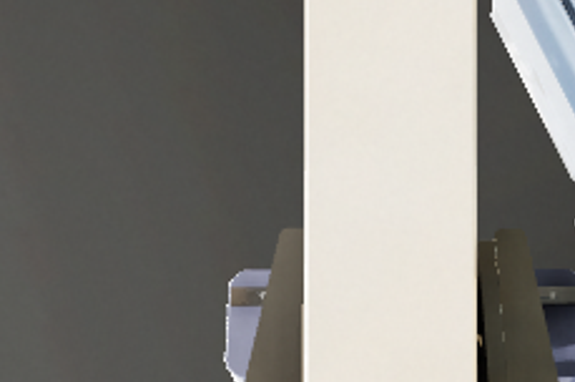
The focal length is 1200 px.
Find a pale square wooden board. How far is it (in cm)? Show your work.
Pixel: (415, 16)
Opposite edges: (303, 135), (477, 135)
Span in the image = 477 - 303 = 174 px
True span: about 1.6 cm
Depth = focal length * true span / span in the image = 1200 * 1.6 / 174 = 11.0 cm
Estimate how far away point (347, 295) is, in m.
0.111
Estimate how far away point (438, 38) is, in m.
0.112
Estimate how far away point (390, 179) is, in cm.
11.1
